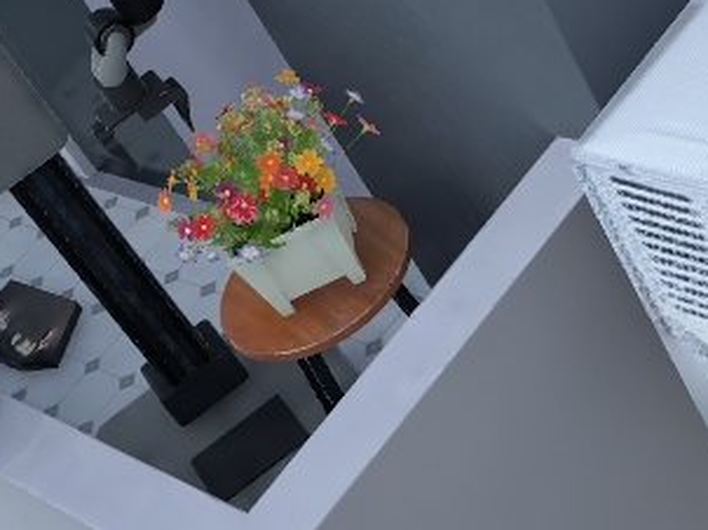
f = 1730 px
how far is it the potted flowers at (289, 212) to the spot at pixel (479, 291)
Use meters. -> I get 0.4 metres.
How much farther into the scene does the dark angular slab at (24, 341) lie than the potted flowers at (289, 212) in meters? -> I'd say 1.6 metres.
Could you work out the distance between the dark angular slab at (24, 341) and the spot at pixel (78, 465) in meters? -> My estimate is 1.8 metres.
I'd like the distance from the camera to the spot at pixel (432, 48). Use meters. -> Close to 2.2 metres.
Based on this photo, what's the distance between the spot at pixel (275, 472) and the spot at pixel (275, 158) in meters? -> About 0.9 metres apart.
closest to cam between the spot at pixel (479, 291) and the spot at pixel (275, 472)? -> That's the spot at pixel (479, 291).
